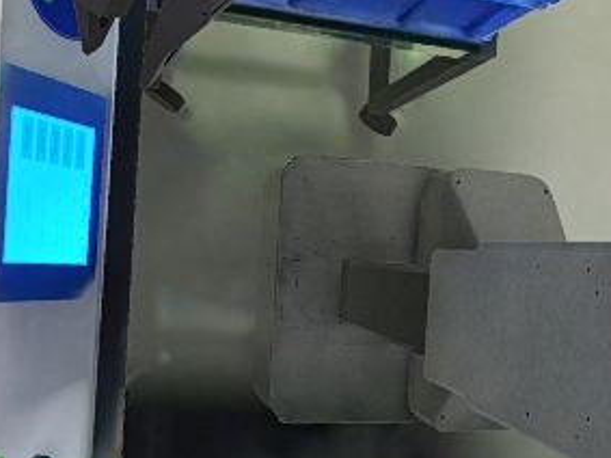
Seen from the camera, pixel (x=171, y=24) lies at a depth of 32.5 cm.
The camera sees pixel (x=320, y=368) at a depth of 128.9 cm.
The range from the camera to pixel (x=510, y=225) is 119.9 cm.
Pixel (x=538, y=415) lies at a distance from pixel (x=320, y=368) of about 72.1 cm.
